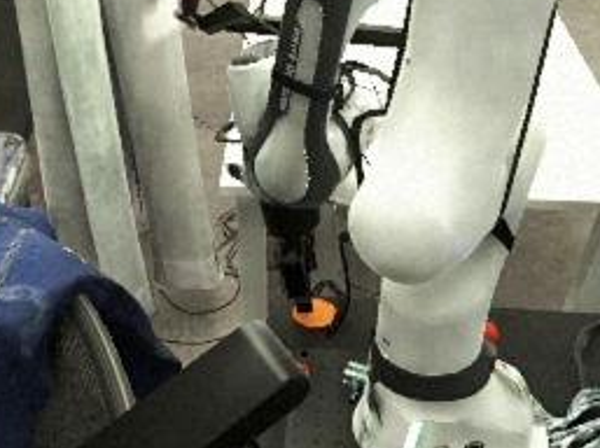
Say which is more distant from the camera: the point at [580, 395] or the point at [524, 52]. the point at [580, 395]
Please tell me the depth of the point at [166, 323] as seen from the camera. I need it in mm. roughly 2274 millimeters
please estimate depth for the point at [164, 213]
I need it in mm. roughly 2044 millimeters
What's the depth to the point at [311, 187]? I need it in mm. roughly 853 millimeters
